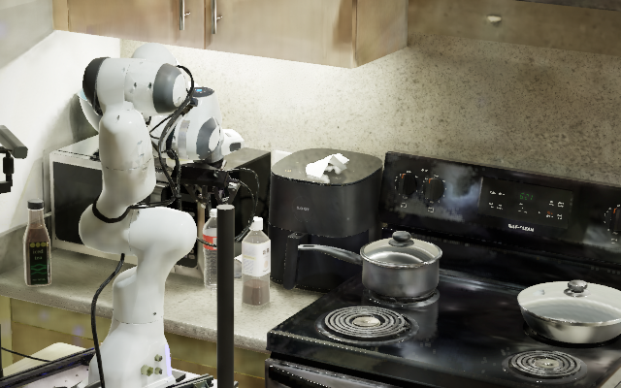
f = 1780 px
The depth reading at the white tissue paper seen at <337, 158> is 438 centimetres.
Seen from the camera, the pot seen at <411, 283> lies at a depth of 418 centimetres.
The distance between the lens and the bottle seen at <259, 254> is 427 centimetres.
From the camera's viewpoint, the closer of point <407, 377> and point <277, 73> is point <407, 377>.
